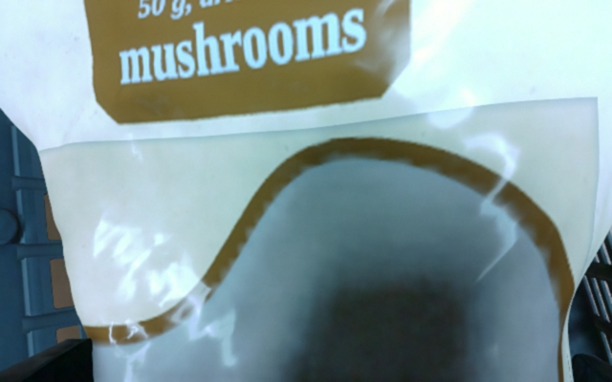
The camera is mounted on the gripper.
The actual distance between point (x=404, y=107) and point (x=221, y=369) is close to 6.4 cm.
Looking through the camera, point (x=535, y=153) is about 6.7 cm away.
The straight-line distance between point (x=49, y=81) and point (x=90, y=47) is 1.8 cm.
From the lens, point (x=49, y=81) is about 10.1 cm away.
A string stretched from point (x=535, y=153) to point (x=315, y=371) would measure 5.5 cm.
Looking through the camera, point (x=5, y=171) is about 22.3 cm away.
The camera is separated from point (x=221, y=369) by 9.1 cm.
